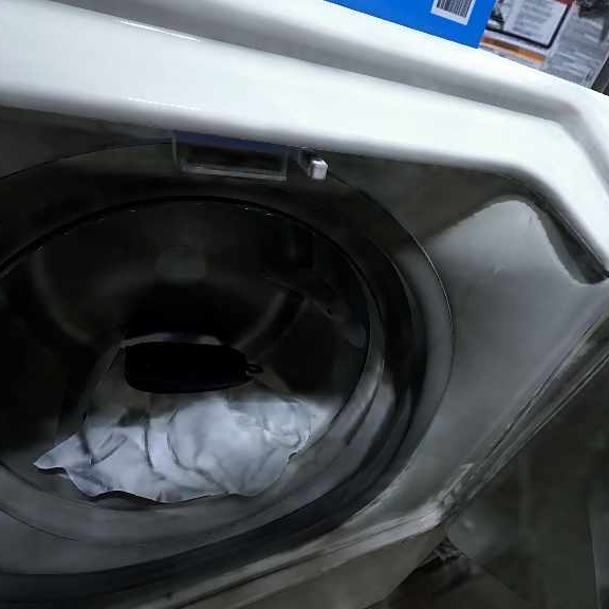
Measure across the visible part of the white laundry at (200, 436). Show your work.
Actual span ≈ 27.8 cm
Opposite edges: (82, 425), (302, 446)
Apparent span = √((302 − 82)² + (446 − 425)²) = 221 px
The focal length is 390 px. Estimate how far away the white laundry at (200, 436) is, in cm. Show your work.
Distance = focal length × actual span / apparent span = 390 × 27.8 / 221 = 49.1 cm
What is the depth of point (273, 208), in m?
0.344
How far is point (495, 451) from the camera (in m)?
0.427
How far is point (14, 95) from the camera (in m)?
0.149
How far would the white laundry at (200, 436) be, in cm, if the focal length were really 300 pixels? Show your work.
Distance = focal length × actual span / apparent span = 300 × 27.8 / 221 = 37.7 cm
